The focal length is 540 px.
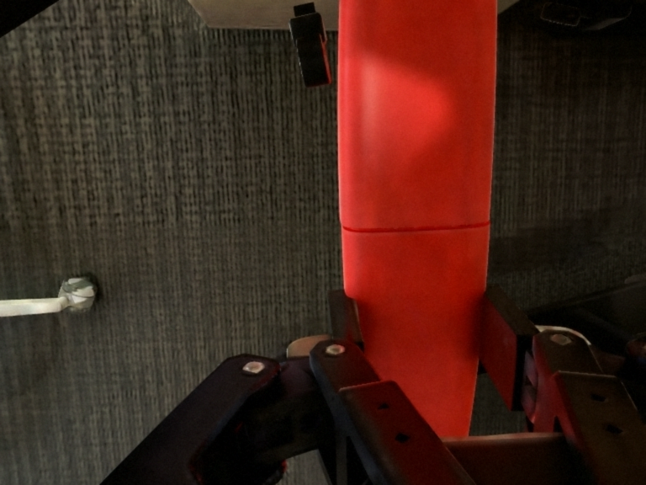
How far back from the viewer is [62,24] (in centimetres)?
85.2

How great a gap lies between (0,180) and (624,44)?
1.049 metres

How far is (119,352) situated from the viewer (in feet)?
3.109

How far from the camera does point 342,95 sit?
140mm

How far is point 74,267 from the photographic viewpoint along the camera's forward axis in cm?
91.9

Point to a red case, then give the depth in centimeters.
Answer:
[389,144], 14.1 centimeters

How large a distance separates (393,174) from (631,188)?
940 mm

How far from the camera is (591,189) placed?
926mm

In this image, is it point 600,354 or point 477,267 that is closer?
point 600,354

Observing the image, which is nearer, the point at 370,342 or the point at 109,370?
the point at 370,342

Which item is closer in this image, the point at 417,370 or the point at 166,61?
the point at 417,370

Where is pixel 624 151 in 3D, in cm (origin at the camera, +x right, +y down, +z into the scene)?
(51.2, -15.3, 91.7)

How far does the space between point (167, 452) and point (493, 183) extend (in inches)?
35.28

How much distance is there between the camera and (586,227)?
3.077ft

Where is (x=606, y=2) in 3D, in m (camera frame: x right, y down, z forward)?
(0.373, -0.316, 0.711)

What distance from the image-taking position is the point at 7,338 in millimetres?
936

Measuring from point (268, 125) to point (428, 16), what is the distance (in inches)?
30.65

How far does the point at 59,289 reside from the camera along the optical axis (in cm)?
92.4
